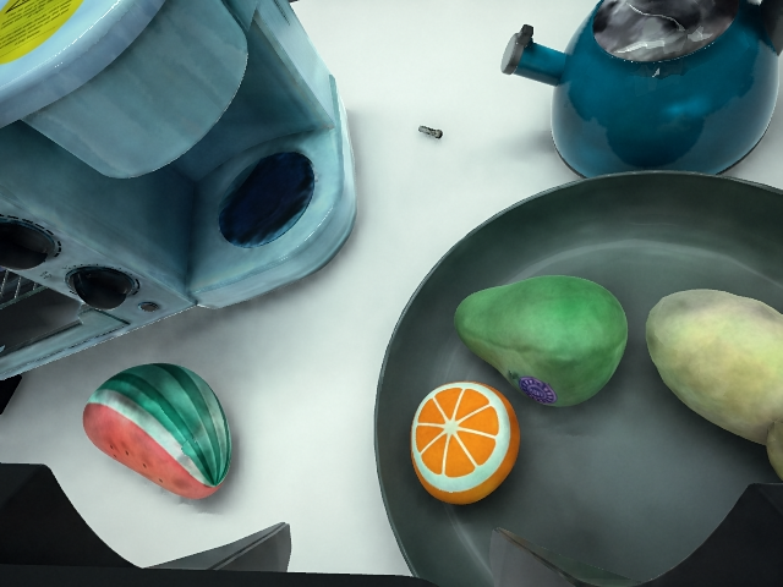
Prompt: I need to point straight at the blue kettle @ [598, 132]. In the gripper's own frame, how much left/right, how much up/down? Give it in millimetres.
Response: right by 114 mm and up by 97 mm

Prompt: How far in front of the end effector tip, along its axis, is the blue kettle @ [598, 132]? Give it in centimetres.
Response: 18.5 cm

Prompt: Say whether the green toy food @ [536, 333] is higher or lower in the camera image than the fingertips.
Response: higher

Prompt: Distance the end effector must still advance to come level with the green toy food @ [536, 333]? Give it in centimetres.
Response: 8.7 cm

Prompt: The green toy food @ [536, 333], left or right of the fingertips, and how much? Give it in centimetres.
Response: right by 6.4 cm

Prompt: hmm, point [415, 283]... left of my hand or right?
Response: right

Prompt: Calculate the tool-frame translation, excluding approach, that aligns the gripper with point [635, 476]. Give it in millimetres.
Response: right by 114 mm and down by 45 mm

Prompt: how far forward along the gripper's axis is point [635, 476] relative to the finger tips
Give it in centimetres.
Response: 7.1 cm

